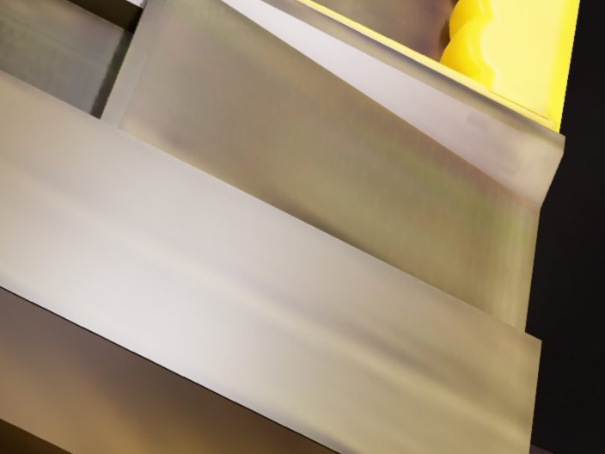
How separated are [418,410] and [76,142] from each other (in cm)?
6.9

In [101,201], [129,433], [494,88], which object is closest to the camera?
[129,433]

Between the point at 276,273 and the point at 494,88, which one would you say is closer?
the point at 276,273

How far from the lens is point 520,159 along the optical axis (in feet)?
1.910

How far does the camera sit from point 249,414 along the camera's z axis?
1.541 feet

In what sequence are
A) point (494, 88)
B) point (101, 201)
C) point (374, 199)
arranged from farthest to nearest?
1. point (494, 88)
2. point (374, 199)
3. point (101, 201)

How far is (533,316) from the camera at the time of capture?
231.2cm

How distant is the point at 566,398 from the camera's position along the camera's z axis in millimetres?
2356

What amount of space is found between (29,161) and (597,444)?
74.99 inches

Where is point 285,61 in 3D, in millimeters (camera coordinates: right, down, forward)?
(-3, -29, 571)

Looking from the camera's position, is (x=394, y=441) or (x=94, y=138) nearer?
(x=394, y=441)

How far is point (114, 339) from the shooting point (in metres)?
0.468

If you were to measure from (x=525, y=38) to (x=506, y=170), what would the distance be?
4.6 centimetres

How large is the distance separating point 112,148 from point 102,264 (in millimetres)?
34

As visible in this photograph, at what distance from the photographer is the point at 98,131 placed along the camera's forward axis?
0.513 m

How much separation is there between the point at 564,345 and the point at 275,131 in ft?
5.882

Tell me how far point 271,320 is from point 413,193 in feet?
0.242

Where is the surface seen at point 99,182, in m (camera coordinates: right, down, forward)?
(-0.031, -0.007, 0.501)

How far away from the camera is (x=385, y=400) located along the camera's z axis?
1.604ft

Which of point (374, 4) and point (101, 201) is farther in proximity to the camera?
point (374, 4)

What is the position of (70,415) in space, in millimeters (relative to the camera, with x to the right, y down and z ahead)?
(-33, 27, 464)

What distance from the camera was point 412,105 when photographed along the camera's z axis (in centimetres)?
58.0

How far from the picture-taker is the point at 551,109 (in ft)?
1.962
